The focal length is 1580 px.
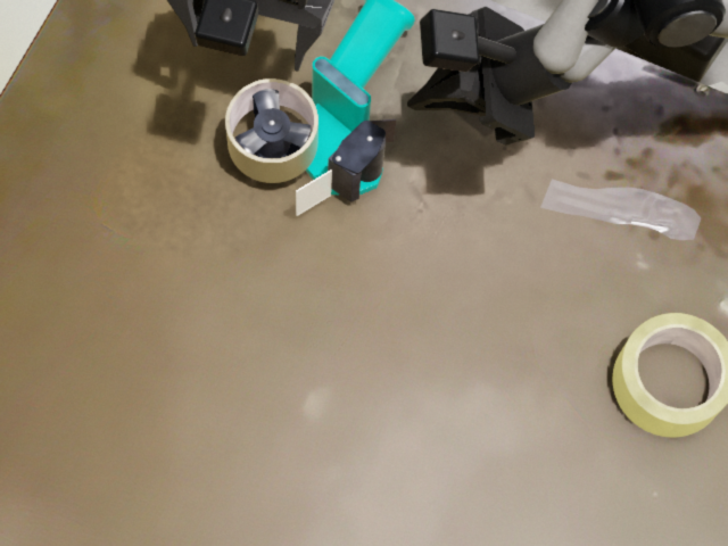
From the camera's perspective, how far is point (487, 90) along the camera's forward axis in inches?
50.69

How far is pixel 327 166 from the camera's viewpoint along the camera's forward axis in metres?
1.486

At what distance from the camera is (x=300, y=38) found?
1.331m

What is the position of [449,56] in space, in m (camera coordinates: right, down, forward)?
(0.067, -0.169, 1.234)

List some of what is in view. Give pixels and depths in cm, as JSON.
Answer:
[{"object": "yellowish tape roll", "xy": [696, 337], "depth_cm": 141.0}, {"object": "clear tape strip", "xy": [673, 223], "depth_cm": 148.6}, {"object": "teal tape dispenser", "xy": [354, 174], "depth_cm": 141.6}, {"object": "beige hollow cylinder", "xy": [288, 98], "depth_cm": 147.5}]

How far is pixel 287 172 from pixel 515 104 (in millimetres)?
244

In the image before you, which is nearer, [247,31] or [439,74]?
[247,31]

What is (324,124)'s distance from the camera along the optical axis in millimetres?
1501

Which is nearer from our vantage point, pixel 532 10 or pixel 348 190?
pixel 348 190

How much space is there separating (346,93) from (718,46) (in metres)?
0.832

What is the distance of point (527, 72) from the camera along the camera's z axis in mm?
1278

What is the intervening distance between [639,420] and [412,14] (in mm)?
441

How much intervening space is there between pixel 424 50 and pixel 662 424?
40.0 centimetres

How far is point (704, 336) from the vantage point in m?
1.401

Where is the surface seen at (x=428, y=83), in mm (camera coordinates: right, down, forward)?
(55, -161, 1344)

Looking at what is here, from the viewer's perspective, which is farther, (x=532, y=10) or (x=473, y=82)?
(x=532, y=10)

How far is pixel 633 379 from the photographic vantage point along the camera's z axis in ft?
4.542

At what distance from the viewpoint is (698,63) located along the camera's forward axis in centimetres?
210.8
